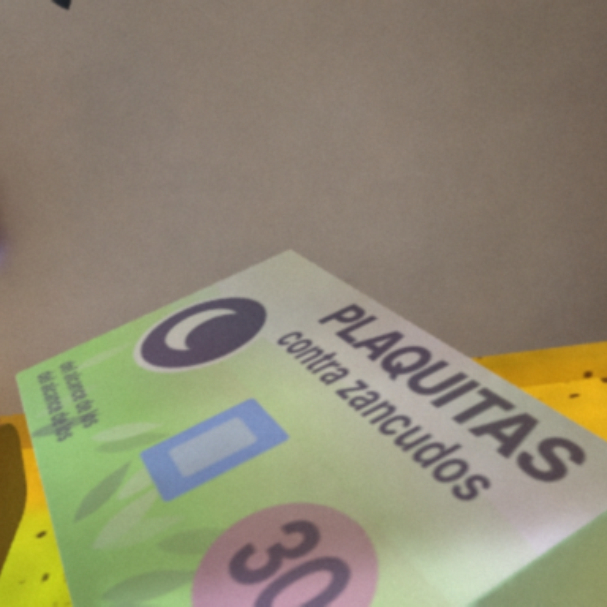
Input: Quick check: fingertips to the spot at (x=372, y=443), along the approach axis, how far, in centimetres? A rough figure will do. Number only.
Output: 1
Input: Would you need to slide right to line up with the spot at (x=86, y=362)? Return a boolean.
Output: False
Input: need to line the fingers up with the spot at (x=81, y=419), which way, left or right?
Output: left
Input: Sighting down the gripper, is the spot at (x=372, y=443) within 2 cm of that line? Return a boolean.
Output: True
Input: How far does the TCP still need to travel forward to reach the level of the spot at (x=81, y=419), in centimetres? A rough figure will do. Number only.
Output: 4
